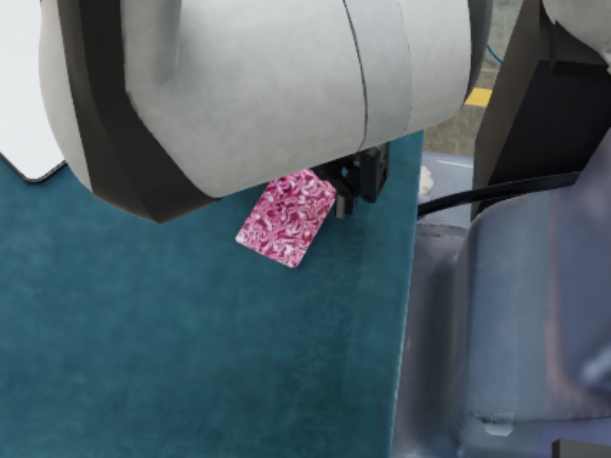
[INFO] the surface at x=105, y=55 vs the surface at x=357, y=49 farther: the surface at x=357, y=49
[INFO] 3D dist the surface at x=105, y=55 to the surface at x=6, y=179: 44.5 cm
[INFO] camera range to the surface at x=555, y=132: 73.5 cm
